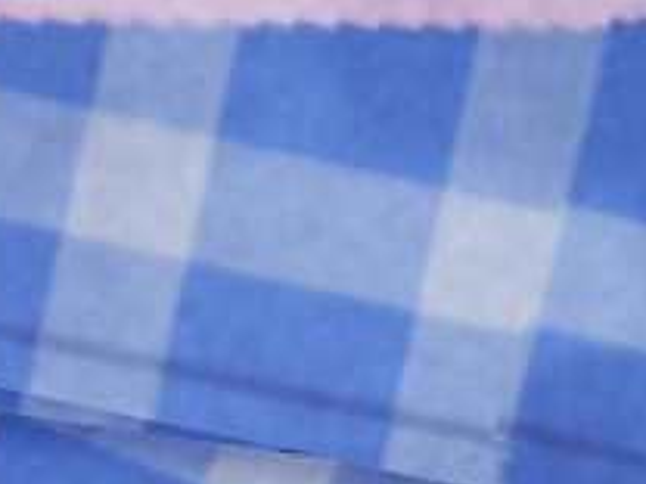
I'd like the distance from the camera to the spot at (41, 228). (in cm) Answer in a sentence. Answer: From the lens, the spot at (41, 228) is about 15.9 centimetres away.
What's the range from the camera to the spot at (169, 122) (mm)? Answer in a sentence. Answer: Seen from the camera, the spot at (169, 122) lies at a depth of 158 millimetres.
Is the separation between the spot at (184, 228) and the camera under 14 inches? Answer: yes
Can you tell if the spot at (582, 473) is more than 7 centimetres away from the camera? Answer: yes
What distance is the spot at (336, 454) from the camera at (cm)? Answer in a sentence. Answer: The z-distance from the camera to the spot at (336, 454) is 15.8 centimetres.
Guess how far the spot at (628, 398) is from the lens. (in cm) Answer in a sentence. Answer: The spot at (628, 398) has a depth from the camera of 15.4 centimetres.
